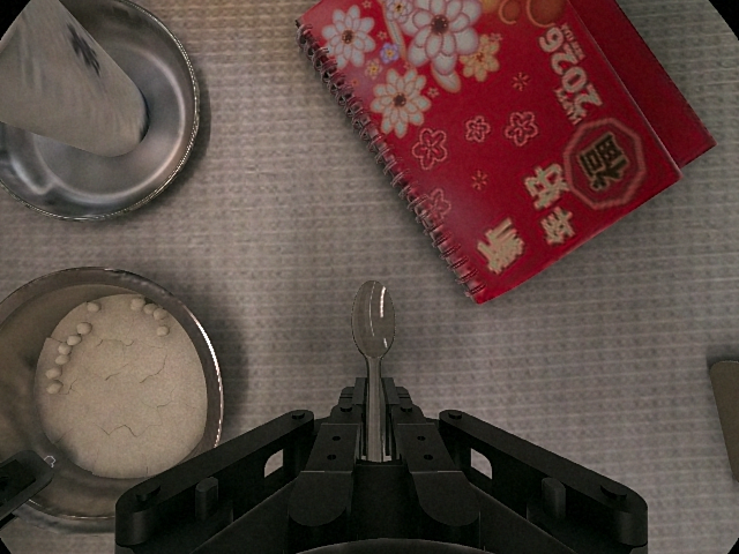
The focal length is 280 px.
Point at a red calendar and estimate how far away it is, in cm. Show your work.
Location: (491, 121)
Opposite edges: (384, 167), (621, 9)
Apparent size = sqrt((621 - 384)^2 + (167 - 9)^2) = 285 px
Physical size ≈ 18.3 cm
Distance = focal length * physical size / apparent size = 280 * 18.3 / 285 = 18.0 cm
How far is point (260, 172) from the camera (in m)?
0.185
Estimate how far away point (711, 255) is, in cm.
18.1
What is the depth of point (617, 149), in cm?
16.6
